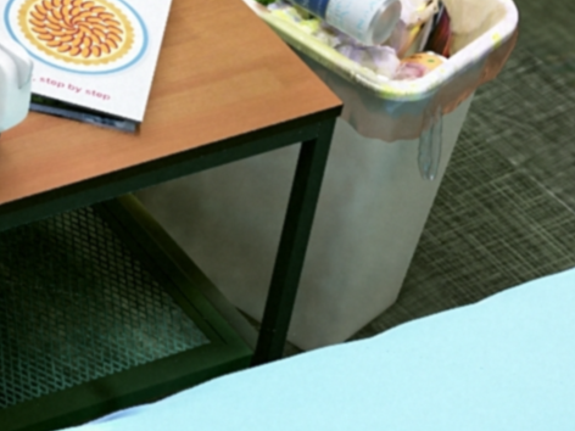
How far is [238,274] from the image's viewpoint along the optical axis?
196.06 inches

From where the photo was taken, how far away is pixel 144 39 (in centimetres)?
453.0

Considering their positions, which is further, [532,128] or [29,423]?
[532,128]

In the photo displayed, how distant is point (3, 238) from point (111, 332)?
0.18m

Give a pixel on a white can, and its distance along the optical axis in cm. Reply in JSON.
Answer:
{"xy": [347, 7], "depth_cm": 479.8}

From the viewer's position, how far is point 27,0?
454.0 centimetres

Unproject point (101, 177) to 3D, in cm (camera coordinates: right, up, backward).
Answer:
(-16.6, 3.4, -439.8)

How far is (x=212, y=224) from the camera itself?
496.7 cm

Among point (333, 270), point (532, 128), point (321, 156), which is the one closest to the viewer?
point (321, 156)

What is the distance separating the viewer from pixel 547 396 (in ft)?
14.19

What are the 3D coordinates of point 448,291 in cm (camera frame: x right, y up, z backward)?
(16.6, -7.9, -509.1)

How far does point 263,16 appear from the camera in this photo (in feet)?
15.60

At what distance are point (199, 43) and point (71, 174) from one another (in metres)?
0.24

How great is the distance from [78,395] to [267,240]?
349mm

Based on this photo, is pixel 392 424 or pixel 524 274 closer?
pixel 392 424

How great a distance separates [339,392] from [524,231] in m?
0.94

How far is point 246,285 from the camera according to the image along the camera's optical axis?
4.98 meters

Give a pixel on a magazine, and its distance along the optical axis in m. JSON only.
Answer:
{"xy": [124, 124], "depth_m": 4.449}

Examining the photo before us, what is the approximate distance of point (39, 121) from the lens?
14.554ft
